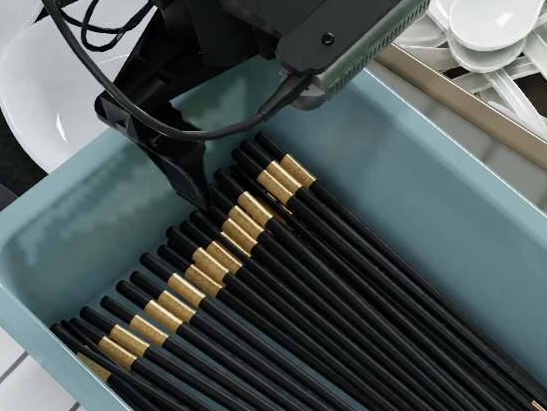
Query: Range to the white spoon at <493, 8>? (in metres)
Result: About 1.176 metres from the camera.
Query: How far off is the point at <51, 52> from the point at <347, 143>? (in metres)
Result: ~0.174 metres
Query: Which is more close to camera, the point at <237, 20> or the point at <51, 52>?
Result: The point at <237, 20> is the nearer one.
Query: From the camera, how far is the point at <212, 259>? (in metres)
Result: Approximately 1.146 metres.
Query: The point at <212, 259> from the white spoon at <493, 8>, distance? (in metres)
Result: Best guess: 0.196 metres.
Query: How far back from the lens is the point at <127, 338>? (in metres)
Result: Roughly 1.127 metres from the viewpoint.
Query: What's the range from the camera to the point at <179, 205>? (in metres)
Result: Its depth is about 1.155 metres.
